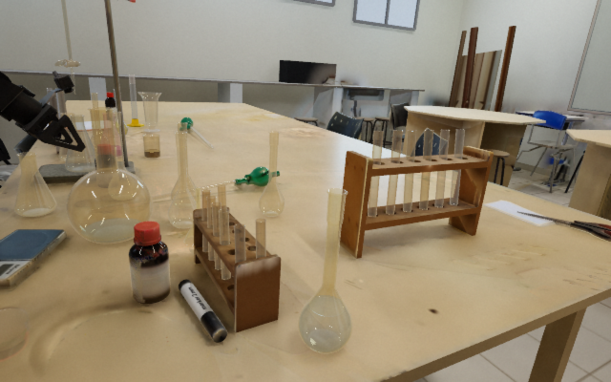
Compute the depth of the spot at pixel <17, 247> in camera coordinates. Reply in plain English.
Answer: Close to 21.5 in.
Now determine: the grey retort stand at <108, 10> or the bottle at <147, 265>, which is farther from the camera? Reply in plain English.
Answer: The grey retort stand lies farther out.
Can you tell if the large round glass flask at <93, 198> is more than 50 in away from the camera?
Answer: no
Camera distance of the clear volumetric flask at <322, 334>? Reply in plain English.
Answer: 15.1 in.
For this image, determine the depth of the tall wooden test tube rack at <472, 159>. Reply in plain English.
Answer: Estimated at 27.3 in.
